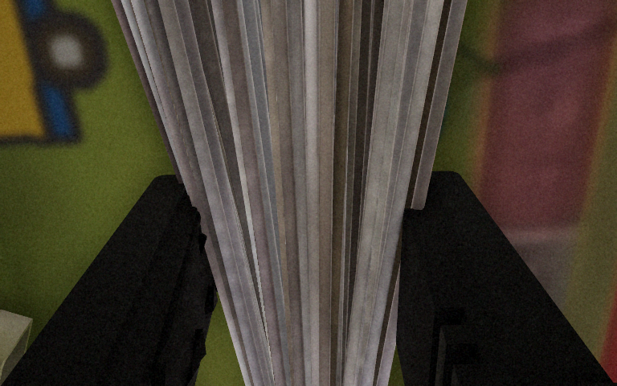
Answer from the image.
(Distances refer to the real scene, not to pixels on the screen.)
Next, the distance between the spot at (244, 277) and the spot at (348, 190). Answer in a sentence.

That's roughly 0.6 inches.

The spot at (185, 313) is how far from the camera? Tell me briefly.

Maybe 2.1 inches.

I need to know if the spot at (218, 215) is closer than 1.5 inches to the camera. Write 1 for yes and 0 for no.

0

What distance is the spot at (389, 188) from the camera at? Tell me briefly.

Roughly 2.3 inches from the viewpoint.

